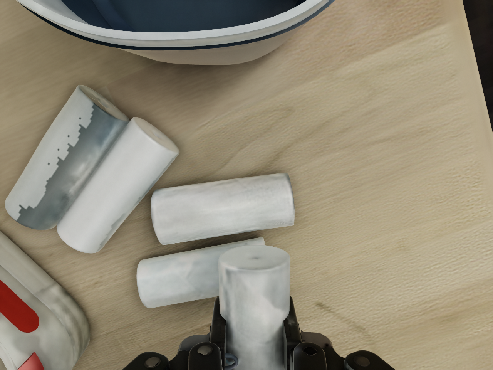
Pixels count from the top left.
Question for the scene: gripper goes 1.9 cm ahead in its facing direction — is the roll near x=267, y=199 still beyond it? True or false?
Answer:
True.
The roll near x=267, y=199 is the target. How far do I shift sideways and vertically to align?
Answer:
Right 0.7 cm / up 5.2 cm.
